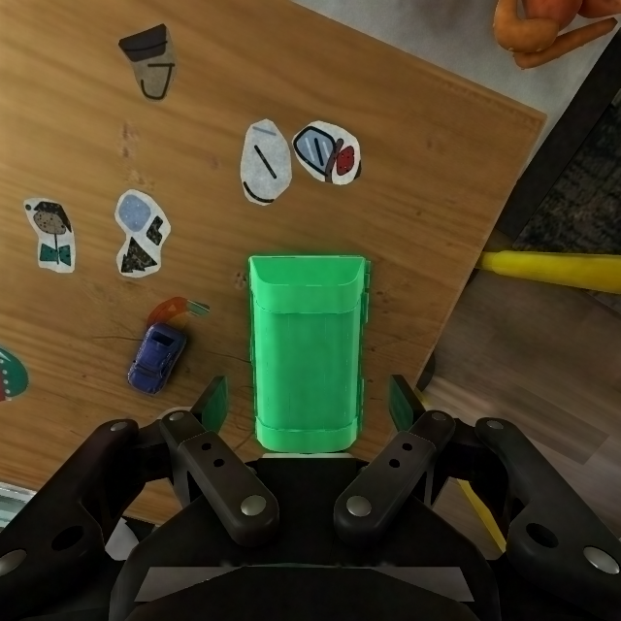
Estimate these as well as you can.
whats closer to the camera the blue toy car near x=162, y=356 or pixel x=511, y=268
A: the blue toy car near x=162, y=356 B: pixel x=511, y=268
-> A
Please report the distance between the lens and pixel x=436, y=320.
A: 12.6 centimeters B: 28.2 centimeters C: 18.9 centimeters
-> B
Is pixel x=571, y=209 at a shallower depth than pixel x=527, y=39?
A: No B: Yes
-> A
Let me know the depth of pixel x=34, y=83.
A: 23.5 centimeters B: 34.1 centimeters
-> A
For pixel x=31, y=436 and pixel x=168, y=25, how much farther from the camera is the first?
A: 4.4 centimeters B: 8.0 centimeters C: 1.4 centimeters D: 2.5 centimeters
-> B
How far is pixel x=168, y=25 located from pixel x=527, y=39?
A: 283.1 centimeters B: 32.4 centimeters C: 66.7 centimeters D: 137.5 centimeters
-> C
